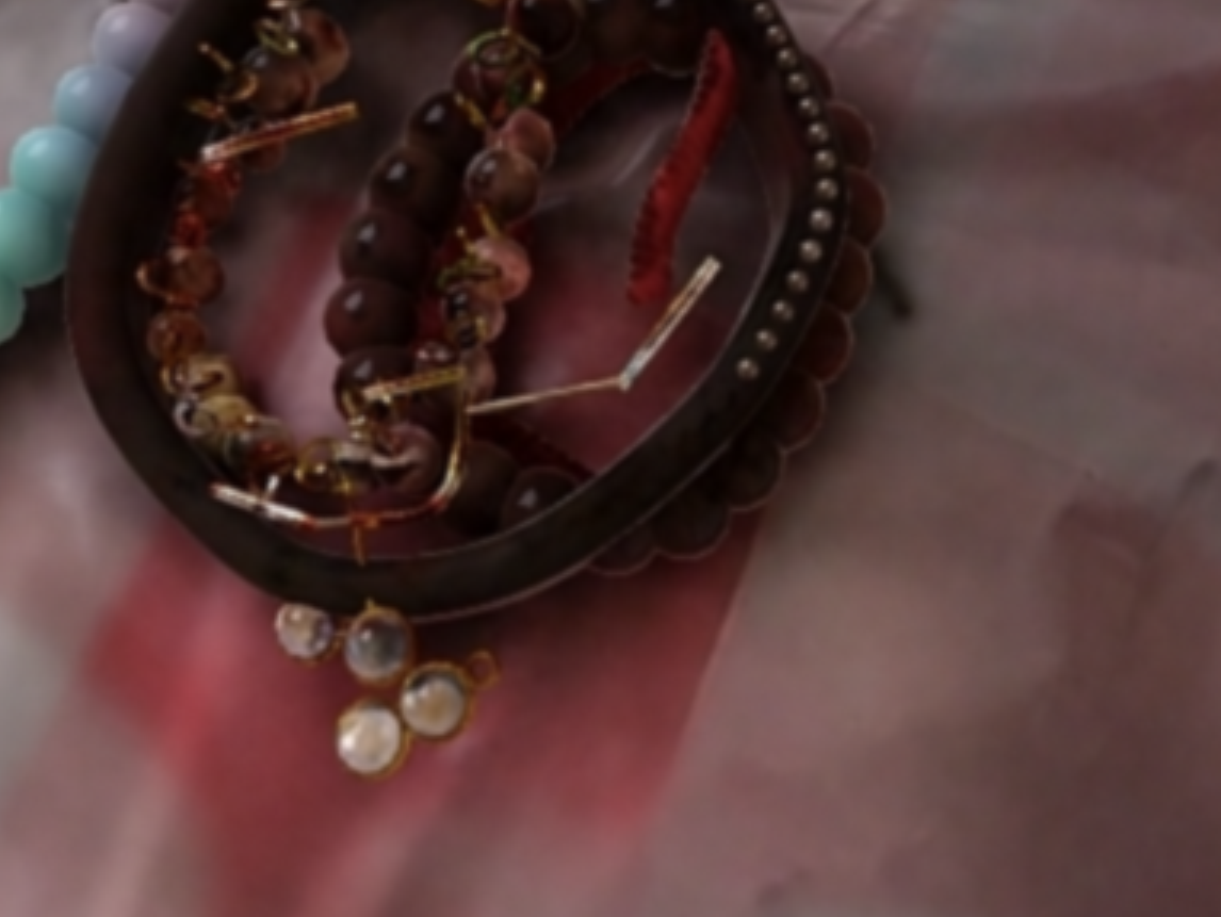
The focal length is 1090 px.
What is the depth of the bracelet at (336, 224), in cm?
10.3
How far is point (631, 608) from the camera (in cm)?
10.9
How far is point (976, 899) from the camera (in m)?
0.105
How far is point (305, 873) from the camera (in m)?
0.103
